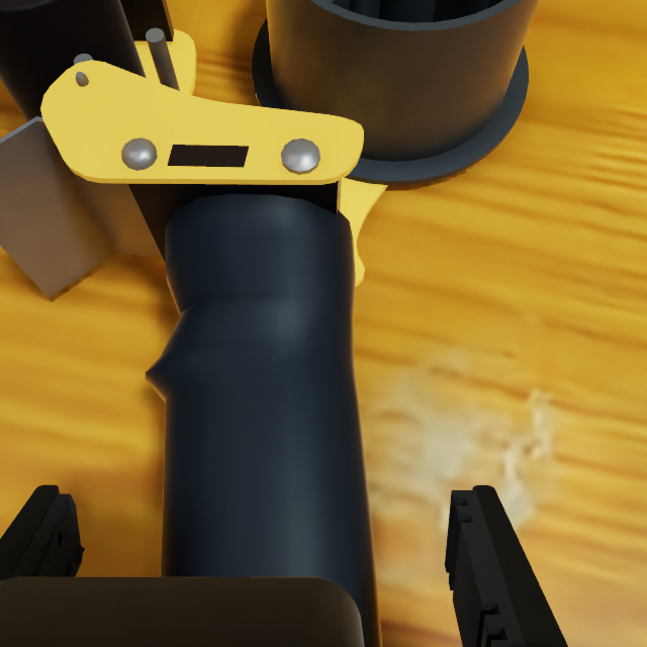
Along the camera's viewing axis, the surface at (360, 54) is seventeen centimetres out.
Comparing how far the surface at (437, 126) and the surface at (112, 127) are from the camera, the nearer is the surface at (112, 127).
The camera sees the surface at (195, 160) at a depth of thirteen centimetres.
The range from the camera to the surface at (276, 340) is fourteen centimetres.
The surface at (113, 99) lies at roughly fourteen centimetres from the camera.
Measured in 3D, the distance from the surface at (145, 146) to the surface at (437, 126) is nine centimetres.
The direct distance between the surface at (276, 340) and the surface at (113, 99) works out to six centimetres.
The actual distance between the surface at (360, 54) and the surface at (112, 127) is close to seven centimetres.
